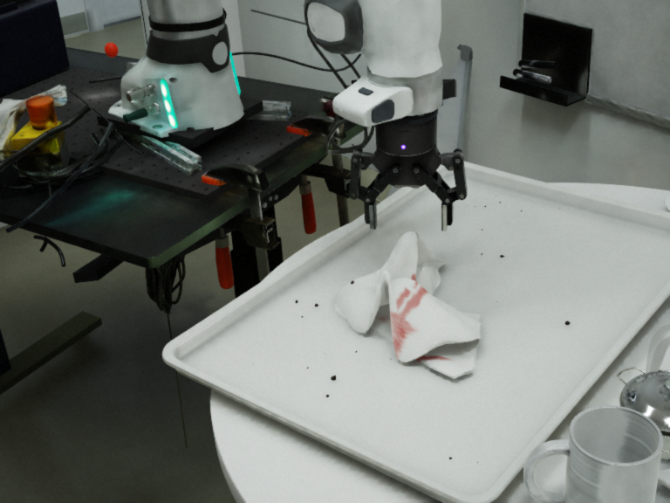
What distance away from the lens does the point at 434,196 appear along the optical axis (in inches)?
58.90

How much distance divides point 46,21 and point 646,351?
128.4cm

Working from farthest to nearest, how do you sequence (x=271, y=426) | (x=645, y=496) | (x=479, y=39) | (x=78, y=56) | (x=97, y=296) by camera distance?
(x=97, y=296) → (x=479, y=39) → (x=78, y=56) → (x=271, y=426) → (x=645, y=496)

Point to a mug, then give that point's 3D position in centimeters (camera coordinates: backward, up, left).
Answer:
[620, 471], at (-83.9, -19.1, -24.9)

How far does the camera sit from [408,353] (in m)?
1.121

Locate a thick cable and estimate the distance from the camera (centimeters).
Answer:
(54, 131), 139.3 centimeters

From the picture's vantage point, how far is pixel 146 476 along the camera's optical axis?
203.5cm

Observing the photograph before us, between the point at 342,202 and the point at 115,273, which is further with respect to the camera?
the point at 115,273

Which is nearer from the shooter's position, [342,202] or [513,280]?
[513,280]

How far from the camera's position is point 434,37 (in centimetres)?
108.5

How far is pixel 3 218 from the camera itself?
137.5 cm

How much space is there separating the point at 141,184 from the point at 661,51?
1223 millimetres

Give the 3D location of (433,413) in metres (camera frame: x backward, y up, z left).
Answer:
(-1.048, -0.176, -0.107)

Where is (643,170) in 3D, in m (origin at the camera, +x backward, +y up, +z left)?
(-2.228, 0.186, -0.712)

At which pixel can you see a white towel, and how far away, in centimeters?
[384,304], 116.9 centimeters

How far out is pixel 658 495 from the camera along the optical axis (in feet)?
3.057

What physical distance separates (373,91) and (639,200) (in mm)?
557

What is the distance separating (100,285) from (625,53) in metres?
1.528

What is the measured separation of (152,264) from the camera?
1.237 m

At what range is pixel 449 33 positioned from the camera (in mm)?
2569
